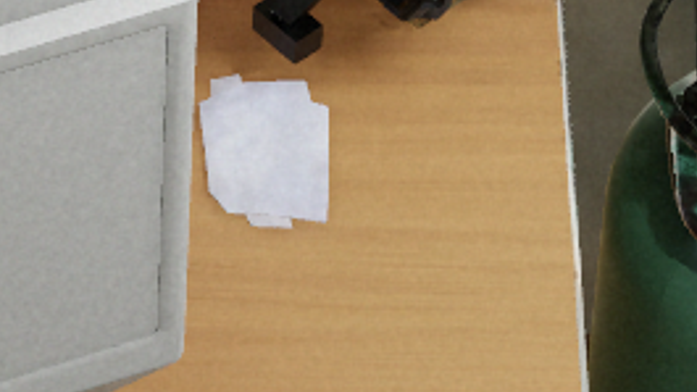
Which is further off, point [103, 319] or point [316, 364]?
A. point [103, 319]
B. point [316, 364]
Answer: B.
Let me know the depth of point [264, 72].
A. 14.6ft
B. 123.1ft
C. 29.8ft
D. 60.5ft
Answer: A.
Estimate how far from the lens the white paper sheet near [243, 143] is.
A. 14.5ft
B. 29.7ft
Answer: A.
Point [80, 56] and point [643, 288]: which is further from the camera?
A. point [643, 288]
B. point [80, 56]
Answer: A.
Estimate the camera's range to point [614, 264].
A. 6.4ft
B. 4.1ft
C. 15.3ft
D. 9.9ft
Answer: C.
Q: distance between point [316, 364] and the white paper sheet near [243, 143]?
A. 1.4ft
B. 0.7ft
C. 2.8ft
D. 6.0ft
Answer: B.
